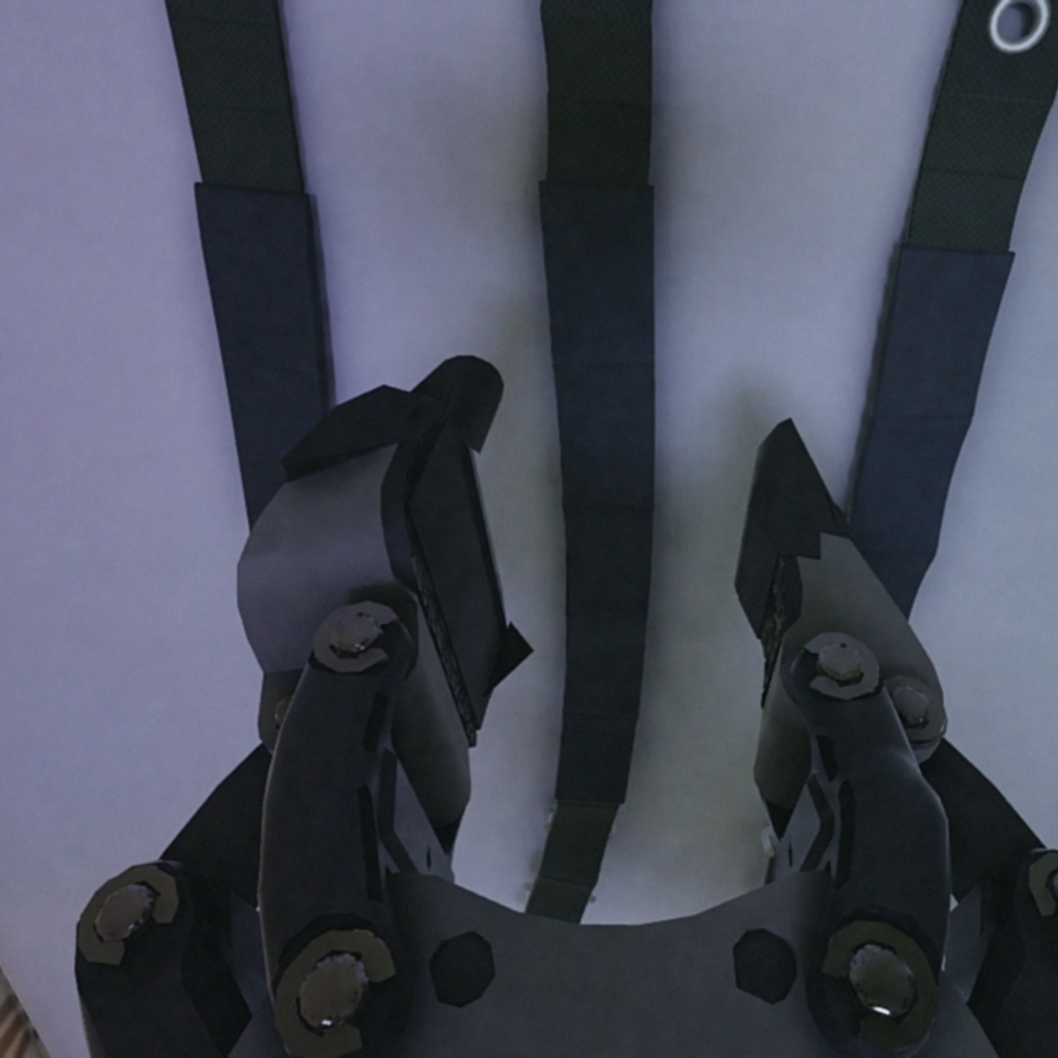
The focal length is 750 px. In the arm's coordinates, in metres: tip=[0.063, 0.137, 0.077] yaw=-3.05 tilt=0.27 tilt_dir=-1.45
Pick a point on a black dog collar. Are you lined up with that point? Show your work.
Black dog collar: pixel (604, 371)
Going straight down, the gripper lands at: (628, 390)
Error right in the picture ~ -0.005 m
Error up in the picture ~ 0.004 m
Picture right, in the arm's axes = (cos(yaw), sin(yaw)) = (cos(-3.05), sin(-3.05)) = (-0.996, -0.091)
Picture up, in the arm's axes = (-sin(yaw), cos(yaw)) = (0.091, -0.996)
Move = error right * picture right + error up * picture up = -0.005 * (-0.996, -0.091) + 0.004 * (0.091, -0.996) = (0.005, -0.004) m
Target = tip + move = (0.063, 0.137) + (0.005, -0.004) = (0.068, 0.133) m
Length of the move = sqrt(0.005**2 + (-0.004)**2) = 0.006 m
Lined up (within 0.02 m)? 0.006 < 0.02, so yes
